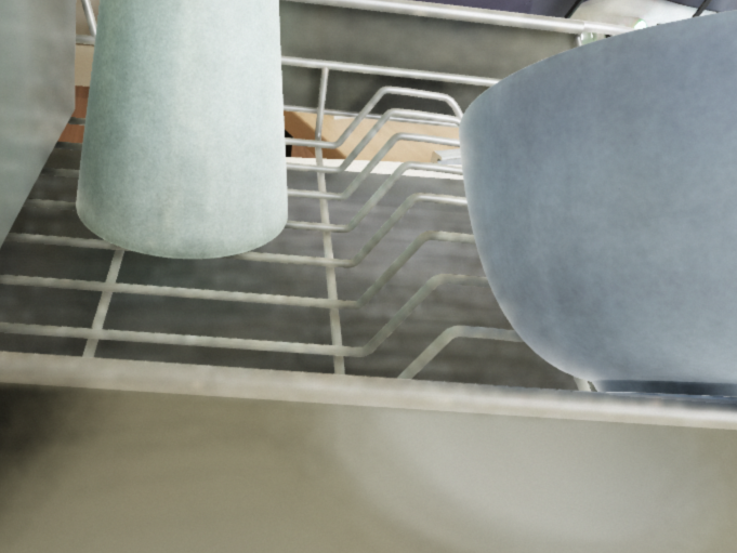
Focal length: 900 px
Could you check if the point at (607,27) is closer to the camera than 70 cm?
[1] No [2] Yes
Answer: 2
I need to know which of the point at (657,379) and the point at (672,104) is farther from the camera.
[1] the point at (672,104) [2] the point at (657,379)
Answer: 2
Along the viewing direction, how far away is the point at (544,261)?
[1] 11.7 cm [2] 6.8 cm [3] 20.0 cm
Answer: 3
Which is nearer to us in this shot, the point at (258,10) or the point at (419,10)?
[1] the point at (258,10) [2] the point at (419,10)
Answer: 1
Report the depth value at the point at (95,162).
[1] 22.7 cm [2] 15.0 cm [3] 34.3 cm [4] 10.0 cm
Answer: 3
